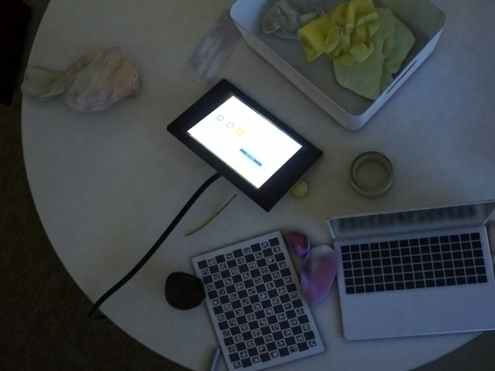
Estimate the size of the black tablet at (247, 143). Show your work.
Actual span ≈ 30.3 cm
Opposite edges: (196, 101), (296, 183)
Span in pixels = √((296 - 196)² + (183 - 101)²) = 129 px
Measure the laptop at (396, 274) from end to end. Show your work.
Actual span ≈ 31.8 cm
Opposite edges: (337, 281), (492, 264)
Span in pixels = √((492 - 337)² + (281 - 264)²) = 156 px
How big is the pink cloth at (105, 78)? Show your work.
Actual span ≈ 18.5 cm
Opposite edges: (62, 91), (137, 69)
Span in pixels = √((137 - 62)² + (91 - 69)²) = 78 px
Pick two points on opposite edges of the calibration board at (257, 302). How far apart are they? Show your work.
Actual span ≈ 27.6 cm
Opposite edges: (237, 243), (278, 364)
Span in pixels = √((278 - 237)² + (364 - 243)²) = 128 px
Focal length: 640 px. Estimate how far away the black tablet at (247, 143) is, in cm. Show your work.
Distance = focal length × actual span / span in pixels = 640 × 30.3 / 129 = 150.3 cm
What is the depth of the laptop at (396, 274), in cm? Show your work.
Distance = focal length × actual span / span in pixels = 640 × 31.8 / 156 = 130.5 cm
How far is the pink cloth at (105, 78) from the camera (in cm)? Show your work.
Distance = focal length × actual span / span in pixels = 640 × 18.5 / 78 = 151.8 cm
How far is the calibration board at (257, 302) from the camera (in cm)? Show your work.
Distance = focal length × actual span / span in pixels = 640 × 27.6 / 128 = 138.0 cm
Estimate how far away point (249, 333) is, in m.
1.413
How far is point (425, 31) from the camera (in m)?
1.447
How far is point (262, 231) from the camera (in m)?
1.460
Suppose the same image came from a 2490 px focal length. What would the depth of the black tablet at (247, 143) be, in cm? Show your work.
Distance = focal length × actual span / span in pixels = 2490 × 30.3 / 129 = 584.9 cm
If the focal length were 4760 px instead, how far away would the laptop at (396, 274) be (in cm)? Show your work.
Distance = focal length × actual span / span in pixels = 4760 × 31.8 / 156 = 970.3 cm
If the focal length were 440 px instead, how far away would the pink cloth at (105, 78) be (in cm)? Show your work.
Distance = focal length × actual span / span in pixels = 440 × 18.5 / 78 = 104.4 cm
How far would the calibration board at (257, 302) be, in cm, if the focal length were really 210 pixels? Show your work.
Distance = focal length × actual span / span in pixels = 210 × 27.6 / 128 = 45.3 cm
